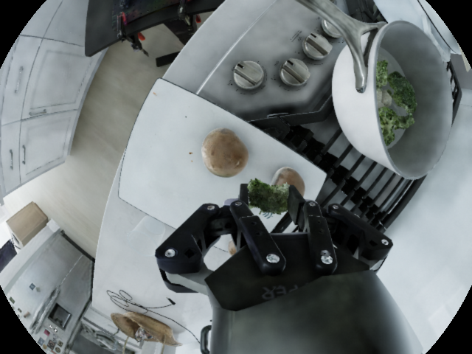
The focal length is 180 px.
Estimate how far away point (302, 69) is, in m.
0.199
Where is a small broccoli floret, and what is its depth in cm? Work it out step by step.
Position in the image: (268, 201)
Endpoints: (266, 212), (268, 183)
Size in the image = √((268 − 266)² + (212 − 183)²) = 29 px
Actual size ≈ 2.5 cm
Depth = focal length × actual size ÷ size in the image = 180 × 2.5 ÷ 29 = 15.5 cm
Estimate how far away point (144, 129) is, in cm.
23.0
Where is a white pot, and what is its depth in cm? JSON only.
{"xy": [414, 151], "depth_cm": 18.2}
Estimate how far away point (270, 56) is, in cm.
22.9
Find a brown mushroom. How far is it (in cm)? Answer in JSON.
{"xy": [217, 144], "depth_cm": 19.4}
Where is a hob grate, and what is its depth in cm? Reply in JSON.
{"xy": [321, 115], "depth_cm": 22.9}
